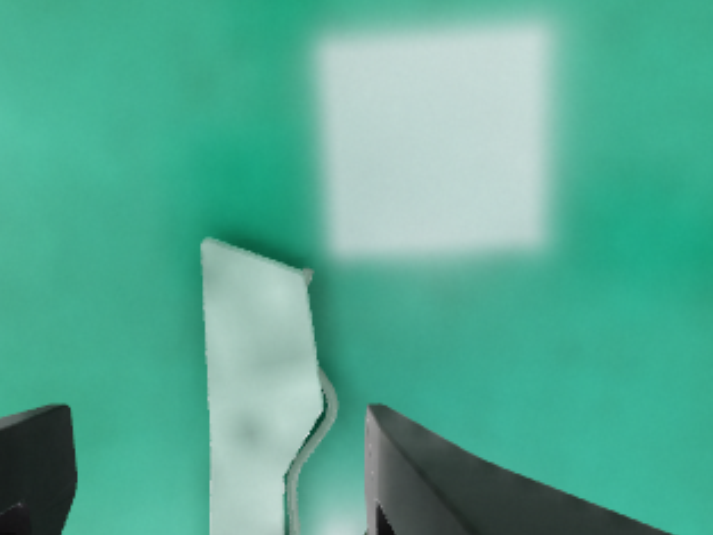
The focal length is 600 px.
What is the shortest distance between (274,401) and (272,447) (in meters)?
0.01

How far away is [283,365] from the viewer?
5.47 inches

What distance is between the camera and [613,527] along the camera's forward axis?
0.04m

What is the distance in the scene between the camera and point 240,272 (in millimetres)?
132

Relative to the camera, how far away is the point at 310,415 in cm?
14.3

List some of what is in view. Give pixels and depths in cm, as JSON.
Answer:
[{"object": "grey-green flat strip", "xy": [263, 303], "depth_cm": 13.4}]

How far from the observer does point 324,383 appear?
14.1 cm

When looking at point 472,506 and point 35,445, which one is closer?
point 472,506

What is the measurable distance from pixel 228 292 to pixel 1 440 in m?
0.07

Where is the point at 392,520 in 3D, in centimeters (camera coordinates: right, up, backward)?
(0.3, -2.7, -6.6)

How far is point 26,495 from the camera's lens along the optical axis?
0.240 feet

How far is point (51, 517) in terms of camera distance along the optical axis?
0.265 ft

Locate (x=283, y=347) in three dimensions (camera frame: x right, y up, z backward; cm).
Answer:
(-1.8, -1.9, -13.8)

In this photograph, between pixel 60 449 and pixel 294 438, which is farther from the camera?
pixel 294 438

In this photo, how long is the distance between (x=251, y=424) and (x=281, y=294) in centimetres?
3.3

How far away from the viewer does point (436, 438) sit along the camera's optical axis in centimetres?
6.6

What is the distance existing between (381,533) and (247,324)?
6.7cm

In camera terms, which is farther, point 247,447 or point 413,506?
point 247,447
